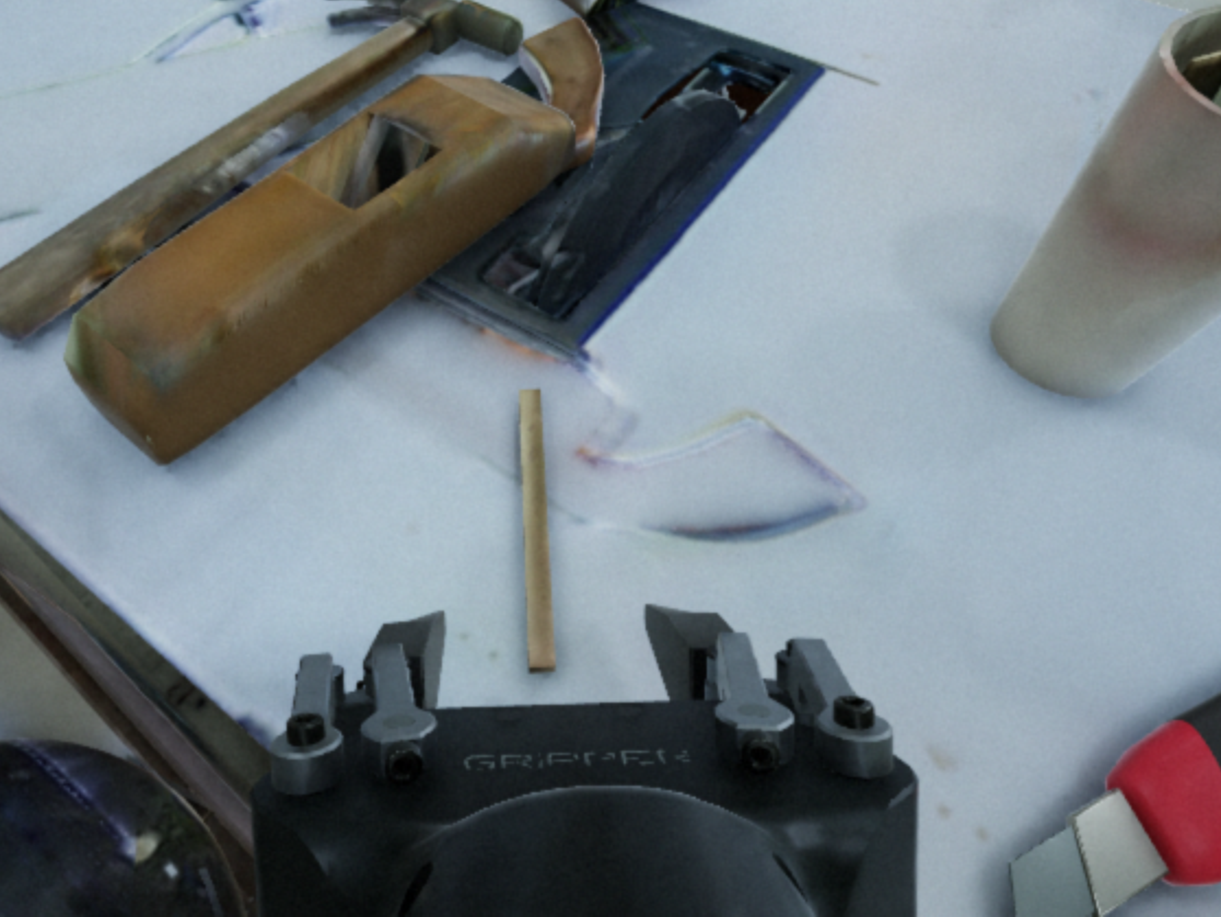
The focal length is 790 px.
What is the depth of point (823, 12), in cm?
46.9
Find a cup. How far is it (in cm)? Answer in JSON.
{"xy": [1184, 176], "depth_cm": 23.3}
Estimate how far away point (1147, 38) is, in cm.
44.3
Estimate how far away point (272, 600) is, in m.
0.28
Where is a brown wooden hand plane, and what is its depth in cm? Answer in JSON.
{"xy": [163, 360], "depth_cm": 27.4}
